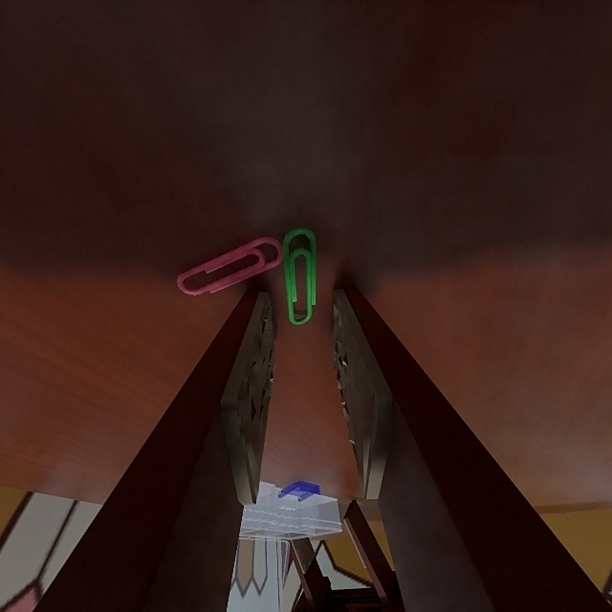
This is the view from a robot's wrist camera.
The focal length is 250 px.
- Looking at this photo, is the pink paper clip at pixel 244,251 or the surface at 459,389 farther from where the picture was taken?
- The surface at 459,389.
- For the green paper clip at pixel 310,267 and the surface at 110,356, whose distance to the camera is larger?
- The surface at 110,356.
- Of the two, the surface at 52,301 and the surface at 484,385, which is closest to the camera?
- The surface at 52,301.
